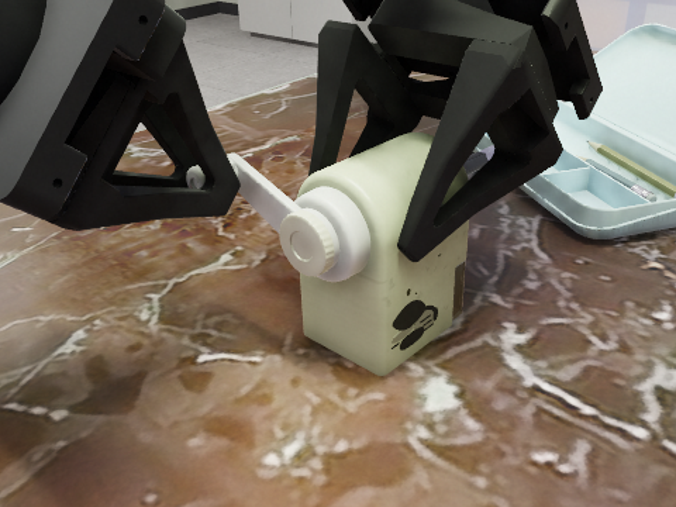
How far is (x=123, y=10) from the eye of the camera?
6.56 inches

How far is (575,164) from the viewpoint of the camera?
1.434 feet

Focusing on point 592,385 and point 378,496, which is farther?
point 592,385

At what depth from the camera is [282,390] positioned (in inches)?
10.98

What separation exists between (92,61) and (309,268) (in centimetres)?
11.6

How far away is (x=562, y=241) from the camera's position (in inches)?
14.93

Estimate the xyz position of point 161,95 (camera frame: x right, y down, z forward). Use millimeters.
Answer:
(-53, -47, 209)

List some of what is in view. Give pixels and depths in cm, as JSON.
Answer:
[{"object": "yellow writing utensil", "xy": [614, 158], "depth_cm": 46.0}, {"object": "cream pencil sharpener", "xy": [406, 309], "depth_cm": 27.8}]

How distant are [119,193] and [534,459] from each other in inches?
6.51

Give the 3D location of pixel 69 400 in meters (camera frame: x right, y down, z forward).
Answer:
(-0.107, 0.059, 0.278)

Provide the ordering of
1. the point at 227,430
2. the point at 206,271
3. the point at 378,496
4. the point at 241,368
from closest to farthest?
1. the point at 378,496
2. the point at 227,430
3. the point at 241,368
4. the point at 206,271

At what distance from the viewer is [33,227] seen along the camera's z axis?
1.356ft

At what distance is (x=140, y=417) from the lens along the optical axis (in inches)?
10.54

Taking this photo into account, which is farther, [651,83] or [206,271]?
[651,83]

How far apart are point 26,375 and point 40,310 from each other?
5.0 centimetres

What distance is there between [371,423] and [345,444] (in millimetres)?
14

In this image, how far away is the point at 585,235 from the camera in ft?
1.236

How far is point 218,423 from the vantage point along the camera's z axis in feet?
0.866
